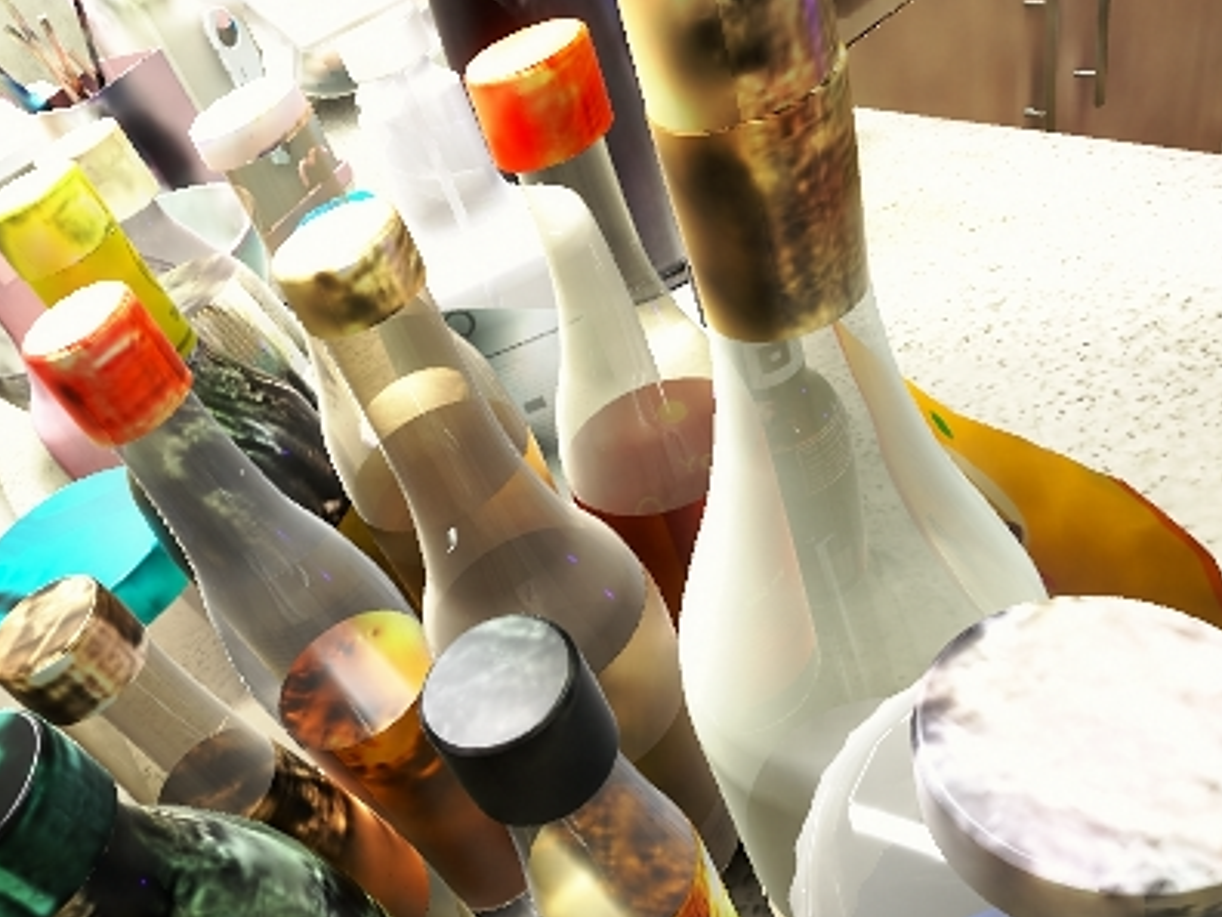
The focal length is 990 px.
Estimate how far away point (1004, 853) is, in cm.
10.8
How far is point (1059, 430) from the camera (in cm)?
42.1
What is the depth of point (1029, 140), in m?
0.57
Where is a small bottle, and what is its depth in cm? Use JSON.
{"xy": [606, 844], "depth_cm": 18.1}
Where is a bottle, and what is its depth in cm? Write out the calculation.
Position in the image: (285, 189)
Opposite edges: (231, 189), (314, 133)
Apparent size = sqrt((314 - 231)**2 + (189 - 133)**2) = 100 px
Physical size ~ 2.4 cm
Depth = focal length * physical size / apparent size = 990 * 2.4 / 100 = 23.8 cm
